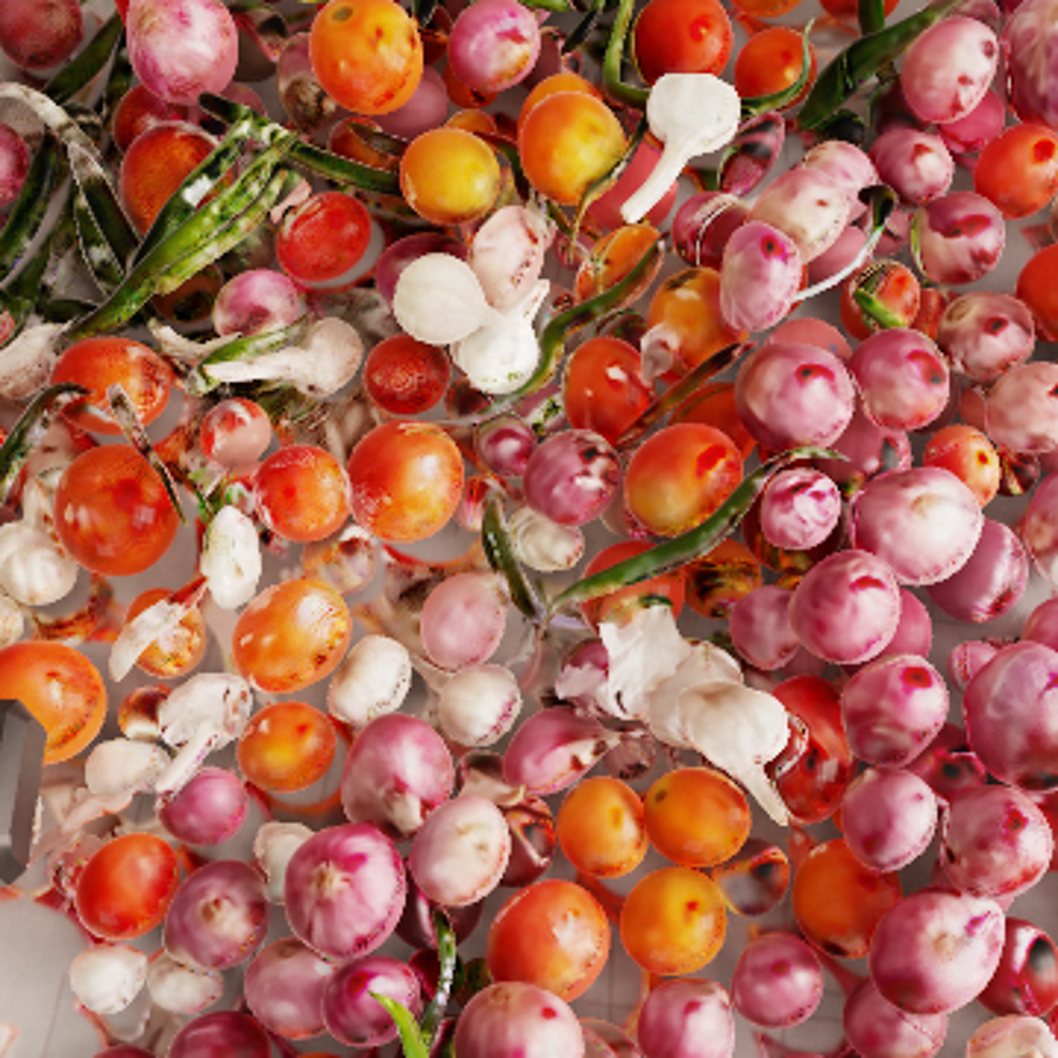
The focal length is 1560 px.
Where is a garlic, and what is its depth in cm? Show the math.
Pixel: (27, 556)
Opposite edges: (6, 526), (75, 571)
Size in pixels = √((75 − 6)² + (571 − 526)²) = 82 px
Actual size ≈ 3.4 cm
Depth = focal length × actual size / size in pixels = 1560 × 3.4 / 82 = 64.7 cm
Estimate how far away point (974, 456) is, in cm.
65.0
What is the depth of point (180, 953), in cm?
61.6
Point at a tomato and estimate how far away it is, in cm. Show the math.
Pixel: (580, 133)
Opposite edges: (532, 183), (602, 103)
Size in pixels = √((602 − 532)² + (183 − 103)²) = 106 px
Actual size ≈ 4.4 cm
Depth = focal length × actual size / size in pixels = 1560 × 4.4 / 106 = 64.8 cm
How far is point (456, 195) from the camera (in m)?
0.659
